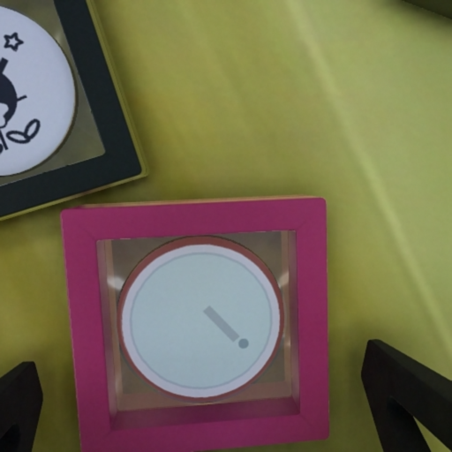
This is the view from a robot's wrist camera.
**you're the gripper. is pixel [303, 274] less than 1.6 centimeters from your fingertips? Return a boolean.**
False

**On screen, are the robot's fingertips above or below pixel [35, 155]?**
Below.

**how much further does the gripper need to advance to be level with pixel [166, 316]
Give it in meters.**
0.008 meters.

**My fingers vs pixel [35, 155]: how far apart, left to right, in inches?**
1.6 inches left.

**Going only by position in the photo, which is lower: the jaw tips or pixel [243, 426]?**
Pixel [243, 426].

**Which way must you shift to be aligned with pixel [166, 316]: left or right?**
Left.

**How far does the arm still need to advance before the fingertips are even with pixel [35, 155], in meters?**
0.023 meters.

